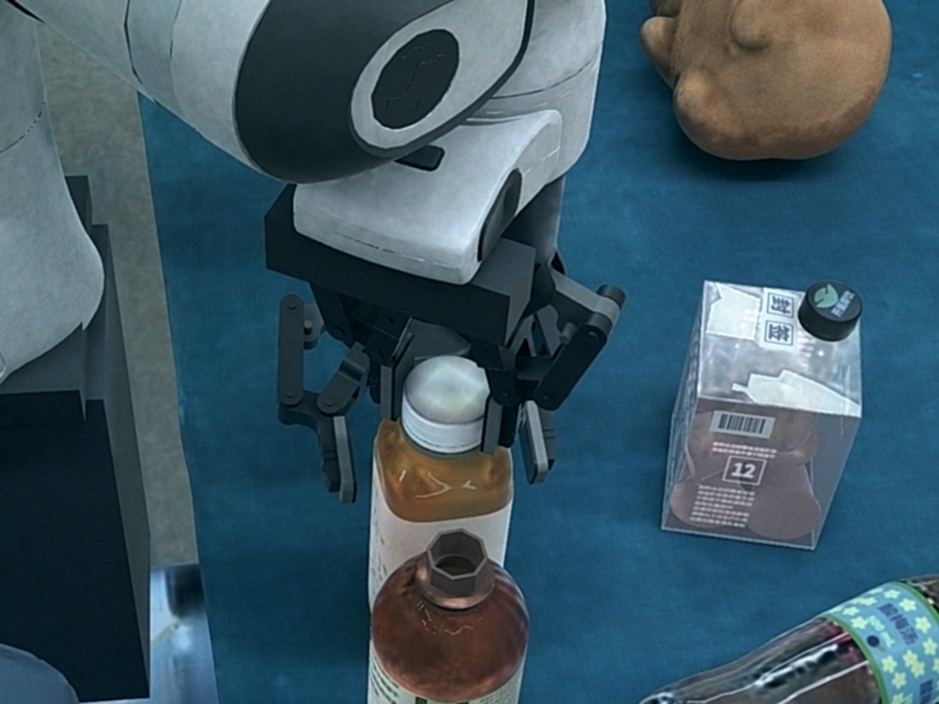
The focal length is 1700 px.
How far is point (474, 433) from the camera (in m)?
0.730
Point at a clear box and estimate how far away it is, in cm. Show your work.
Pixel: (743, 361)
Opposite edges: (750, 540), (784, 289)
Size in pixels = sqrt((784 - 750)^2 + (540 - 289)^2) = 253 px
Actual size ≈ 13.7 cm
Distance = focal length * actual size / size in pixels = 1700 * 13.7 / 253 = 92.1 cm
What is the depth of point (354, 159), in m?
0.483
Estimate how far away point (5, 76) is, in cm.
81.8
